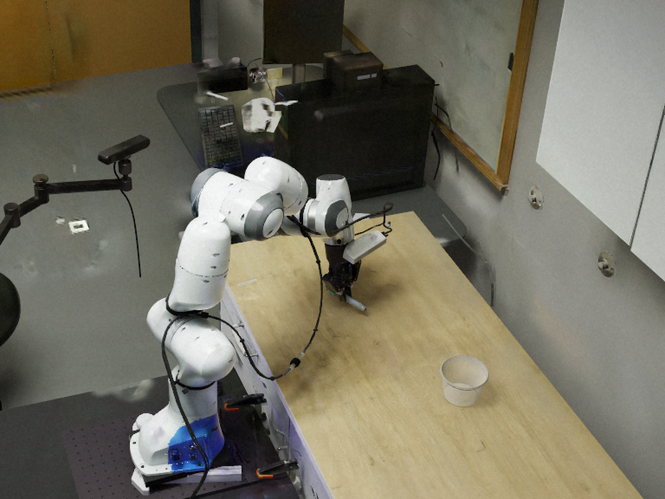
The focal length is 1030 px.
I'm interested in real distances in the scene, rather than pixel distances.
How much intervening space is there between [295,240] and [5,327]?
1011mm

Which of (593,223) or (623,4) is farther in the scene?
(593,223)

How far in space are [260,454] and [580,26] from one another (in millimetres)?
1256

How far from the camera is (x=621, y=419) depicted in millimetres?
2972

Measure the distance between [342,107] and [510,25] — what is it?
0.585 metres

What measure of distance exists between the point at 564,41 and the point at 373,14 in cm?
169.4

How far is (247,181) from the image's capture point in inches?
87.40

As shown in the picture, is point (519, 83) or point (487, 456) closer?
point (487, 456)

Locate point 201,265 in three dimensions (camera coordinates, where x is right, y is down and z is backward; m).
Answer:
(-0.275, 0.034, -2.167)

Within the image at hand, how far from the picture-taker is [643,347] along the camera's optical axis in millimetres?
2804

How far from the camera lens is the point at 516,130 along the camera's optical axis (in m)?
3.172

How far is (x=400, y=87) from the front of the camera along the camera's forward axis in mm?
3347

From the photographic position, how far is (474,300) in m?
2.838

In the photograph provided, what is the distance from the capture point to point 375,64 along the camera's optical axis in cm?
327.6

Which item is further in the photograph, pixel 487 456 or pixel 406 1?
pixel 406 1

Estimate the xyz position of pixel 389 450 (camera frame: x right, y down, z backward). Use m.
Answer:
(0.130, 0.460, -2.373)

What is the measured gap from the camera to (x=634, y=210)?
2.221m

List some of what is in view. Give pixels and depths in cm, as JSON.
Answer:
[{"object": "black box", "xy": [239, 78], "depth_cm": 412.4}, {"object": "keyboard", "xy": [219, 147], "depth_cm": 374.8}, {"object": "dark box", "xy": [345, 73], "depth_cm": 324.5}, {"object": "plastic cup", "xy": [466, 376], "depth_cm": 255.4}]
